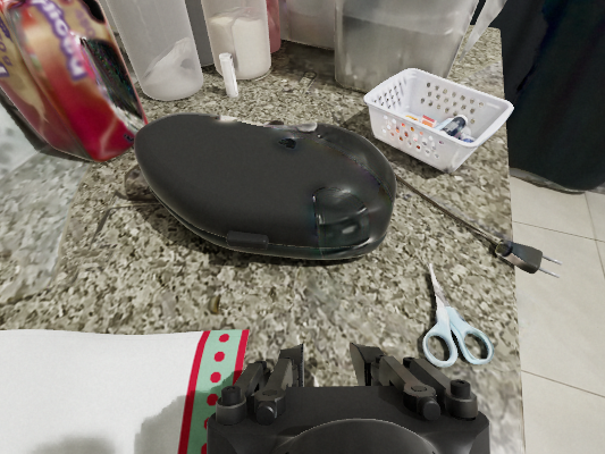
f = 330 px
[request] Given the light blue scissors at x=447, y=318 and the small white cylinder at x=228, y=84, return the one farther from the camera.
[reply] Farther: the small white cylinder
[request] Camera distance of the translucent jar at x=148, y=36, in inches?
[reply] About 17.2 inches from the camera.
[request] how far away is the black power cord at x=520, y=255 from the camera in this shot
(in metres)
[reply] Its depth is about 0.304 metres.
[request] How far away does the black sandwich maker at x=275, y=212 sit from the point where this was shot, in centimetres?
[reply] Approximately 26.6 centimetres.
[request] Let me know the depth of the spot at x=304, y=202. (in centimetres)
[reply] About 26.9 centimetres from the camera.
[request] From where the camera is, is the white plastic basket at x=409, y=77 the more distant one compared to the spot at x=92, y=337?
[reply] Yes.
